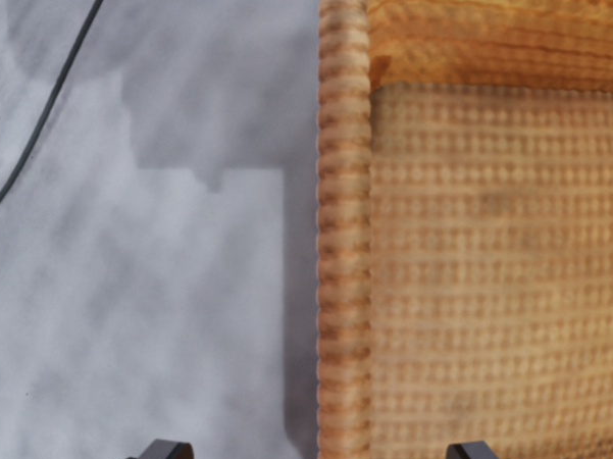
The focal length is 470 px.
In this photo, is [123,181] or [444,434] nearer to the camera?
[444,434]

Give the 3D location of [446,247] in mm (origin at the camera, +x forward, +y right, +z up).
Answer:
(230, 71, -10)

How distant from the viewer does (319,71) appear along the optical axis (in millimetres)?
122

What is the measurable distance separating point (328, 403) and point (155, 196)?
17.1 cm

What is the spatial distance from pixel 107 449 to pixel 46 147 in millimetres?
188

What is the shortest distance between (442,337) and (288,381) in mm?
84

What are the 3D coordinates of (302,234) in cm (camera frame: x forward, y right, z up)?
(24.2, -0.2, -0.2)

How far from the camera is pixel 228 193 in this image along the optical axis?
0.245 metres

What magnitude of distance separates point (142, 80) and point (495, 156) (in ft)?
0.666

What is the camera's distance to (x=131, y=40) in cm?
25.1

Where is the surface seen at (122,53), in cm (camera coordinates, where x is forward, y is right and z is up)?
(25.1, -11.2, 10.3)

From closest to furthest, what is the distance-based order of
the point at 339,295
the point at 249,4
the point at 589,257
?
the point at 339,295 → the point at 589,257 → the point at 249,4

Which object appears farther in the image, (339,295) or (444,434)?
(444,434)

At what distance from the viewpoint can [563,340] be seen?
0.224 meters

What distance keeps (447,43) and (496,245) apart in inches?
4.20

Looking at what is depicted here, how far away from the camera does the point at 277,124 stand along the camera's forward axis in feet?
0.800

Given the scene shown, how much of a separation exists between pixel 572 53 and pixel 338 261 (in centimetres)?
15.8

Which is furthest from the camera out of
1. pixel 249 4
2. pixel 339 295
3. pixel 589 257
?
pixel 249 4

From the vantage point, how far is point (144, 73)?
0.819 ft

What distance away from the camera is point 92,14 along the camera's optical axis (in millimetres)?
216

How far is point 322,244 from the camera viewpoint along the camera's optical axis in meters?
0.120

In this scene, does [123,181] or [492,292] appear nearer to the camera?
[492,292]

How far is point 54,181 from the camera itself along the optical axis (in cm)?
25.3
